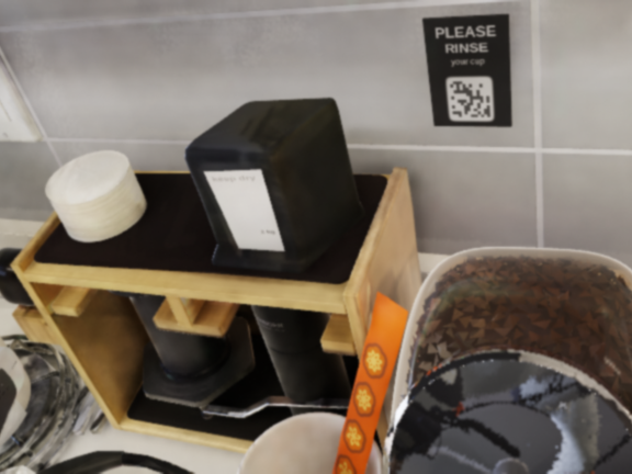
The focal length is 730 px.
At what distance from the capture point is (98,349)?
1.926 ft

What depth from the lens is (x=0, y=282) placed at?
1.749 ft

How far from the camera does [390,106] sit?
0.48 m

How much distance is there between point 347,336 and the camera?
0.45 metres

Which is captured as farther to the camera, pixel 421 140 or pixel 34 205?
pixel 34 205

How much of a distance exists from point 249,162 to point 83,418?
13.69 inches

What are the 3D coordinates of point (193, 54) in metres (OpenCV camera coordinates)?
(-0.084, -0.126, 0.502)

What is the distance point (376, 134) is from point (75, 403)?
14.82 inches

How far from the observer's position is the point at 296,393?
54.0 centimetres

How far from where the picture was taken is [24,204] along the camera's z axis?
0.69m

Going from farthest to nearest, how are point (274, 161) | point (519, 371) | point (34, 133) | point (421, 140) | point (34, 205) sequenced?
1. point (34, 205)
2. point (34, 133)
3. point (421, 140)
4. point (274, 161)
5. point (519, 371)

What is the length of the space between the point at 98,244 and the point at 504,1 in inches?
11.93

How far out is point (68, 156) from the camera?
24.44 inches

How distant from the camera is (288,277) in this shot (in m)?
0.44

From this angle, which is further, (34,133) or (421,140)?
(34,133)

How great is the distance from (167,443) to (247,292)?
0.23 meters

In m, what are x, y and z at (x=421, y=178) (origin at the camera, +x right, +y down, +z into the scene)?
(0.073, -0.041, 0.512)

